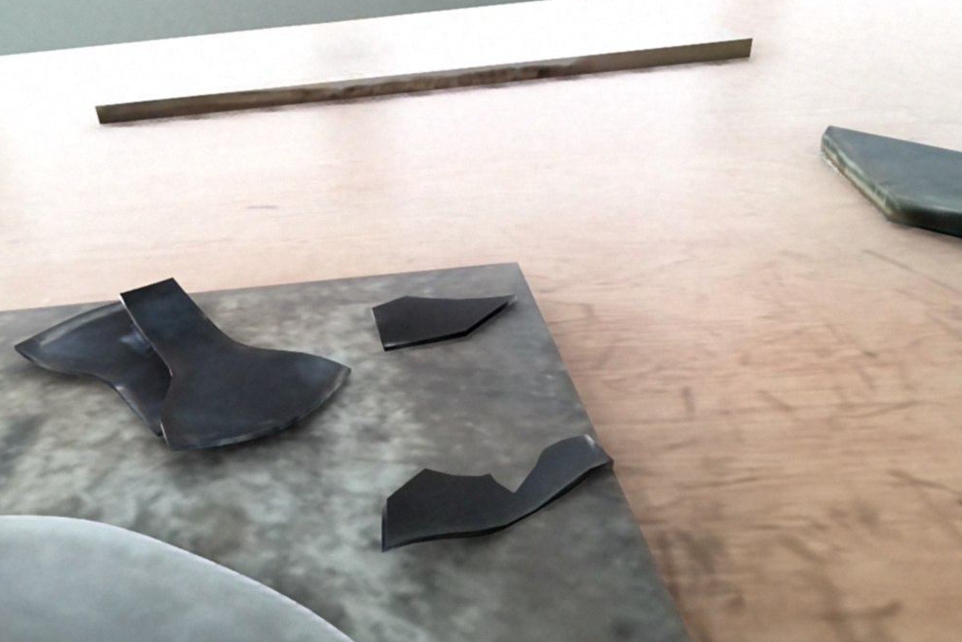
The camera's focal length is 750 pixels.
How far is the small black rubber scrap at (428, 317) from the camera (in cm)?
25.4
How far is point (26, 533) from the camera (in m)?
0.172
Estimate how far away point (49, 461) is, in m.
0.202
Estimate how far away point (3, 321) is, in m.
0.275
